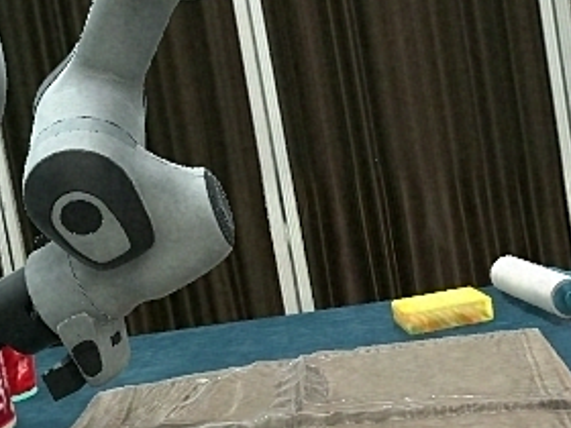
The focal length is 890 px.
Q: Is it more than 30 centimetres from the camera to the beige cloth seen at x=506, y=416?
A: Yes
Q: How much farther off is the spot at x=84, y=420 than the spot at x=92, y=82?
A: 18.8 centimetres farther.
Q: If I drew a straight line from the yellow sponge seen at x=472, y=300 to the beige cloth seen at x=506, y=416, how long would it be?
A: Close to 29.8 centimetres.
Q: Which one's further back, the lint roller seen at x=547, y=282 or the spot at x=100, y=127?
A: It's the lint roller seen at x=547, y=282.
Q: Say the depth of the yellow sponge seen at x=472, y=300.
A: Close to 105.2 centimetres.
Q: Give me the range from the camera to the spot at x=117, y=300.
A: Looks like 73.7 centimetres.
